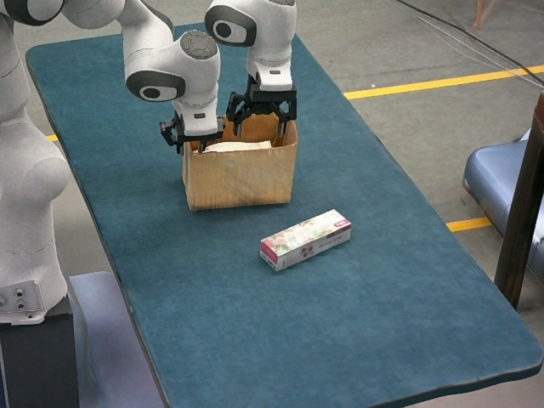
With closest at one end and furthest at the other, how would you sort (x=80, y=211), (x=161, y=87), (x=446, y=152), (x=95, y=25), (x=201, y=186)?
(x=95, y=25) < (x=161, y=87) < (x=201, y=186) < (x=80, y=211) < (x=446, y=152)

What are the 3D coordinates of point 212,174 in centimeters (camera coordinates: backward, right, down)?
(-241.1, -12.6, -6.2)

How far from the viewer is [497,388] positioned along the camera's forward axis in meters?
3.121

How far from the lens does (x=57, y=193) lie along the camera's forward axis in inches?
77.30

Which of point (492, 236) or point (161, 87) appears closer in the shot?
point (161, 87)

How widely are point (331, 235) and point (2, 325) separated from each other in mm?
686

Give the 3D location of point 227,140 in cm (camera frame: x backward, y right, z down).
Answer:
(-252.3, -9.8, -14.0)

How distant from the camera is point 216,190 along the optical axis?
8.005ft

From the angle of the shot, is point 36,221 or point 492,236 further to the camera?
point 492,236

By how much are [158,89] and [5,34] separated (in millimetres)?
368

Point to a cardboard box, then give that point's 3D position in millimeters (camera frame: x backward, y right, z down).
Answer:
(218, 172), at (-2411, -114, -65)

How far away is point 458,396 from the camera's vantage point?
309.1cm

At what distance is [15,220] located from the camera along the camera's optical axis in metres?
2.041

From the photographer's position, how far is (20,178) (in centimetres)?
192.5

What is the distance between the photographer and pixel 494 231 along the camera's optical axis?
144.27 inches

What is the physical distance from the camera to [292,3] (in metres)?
2.242

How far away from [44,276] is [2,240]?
109mm

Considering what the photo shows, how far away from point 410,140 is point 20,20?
7.974ft
